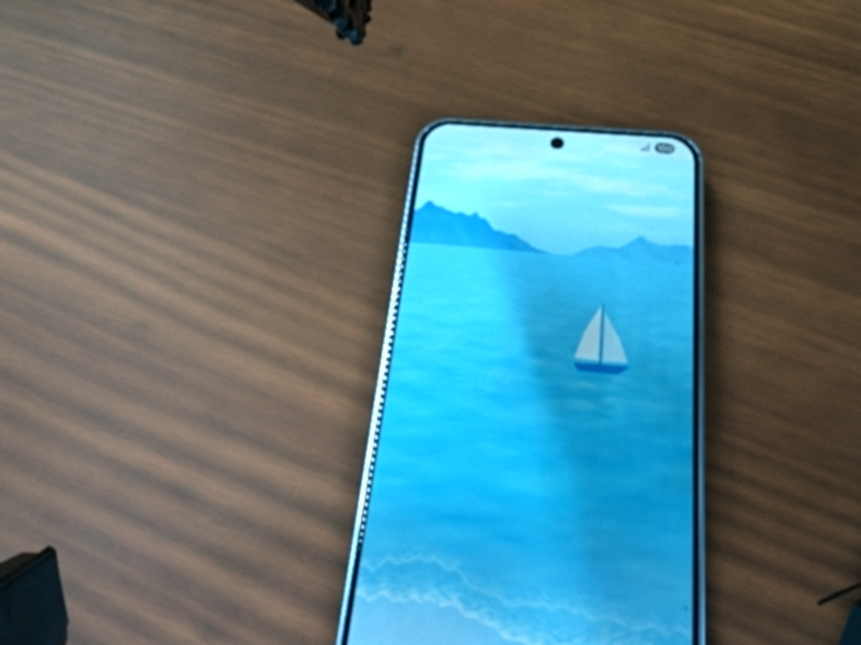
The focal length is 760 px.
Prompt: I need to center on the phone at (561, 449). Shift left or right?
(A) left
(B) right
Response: (B) right

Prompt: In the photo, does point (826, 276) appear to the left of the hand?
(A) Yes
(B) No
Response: (B) No

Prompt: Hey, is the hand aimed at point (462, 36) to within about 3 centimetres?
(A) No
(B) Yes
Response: (A) No

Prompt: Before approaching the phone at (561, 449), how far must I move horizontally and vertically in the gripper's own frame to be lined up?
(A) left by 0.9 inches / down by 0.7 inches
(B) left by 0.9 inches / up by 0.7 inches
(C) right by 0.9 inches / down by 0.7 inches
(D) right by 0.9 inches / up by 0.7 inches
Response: (C) right by 0.9 inches / down by 0.7 inches

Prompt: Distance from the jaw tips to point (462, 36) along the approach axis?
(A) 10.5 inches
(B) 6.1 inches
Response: (B) 6.1 inches

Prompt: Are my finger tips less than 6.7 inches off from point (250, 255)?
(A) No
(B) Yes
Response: (B) Yes

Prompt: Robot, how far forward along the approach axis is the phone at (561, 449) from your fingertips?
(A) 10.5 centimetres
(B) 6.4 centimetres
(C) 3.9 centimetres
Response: (B) 6.4 centimetres

